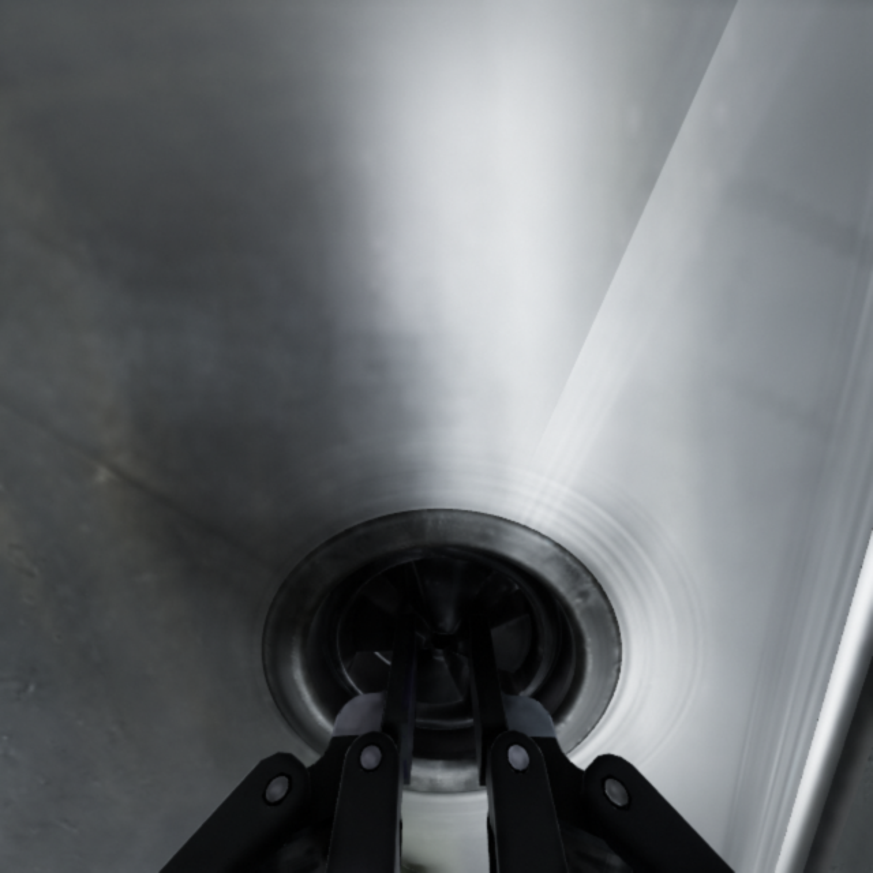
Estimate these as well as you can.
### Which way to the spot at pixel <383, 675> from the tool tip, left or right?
left

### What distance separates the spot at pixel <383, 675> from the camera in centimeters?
13

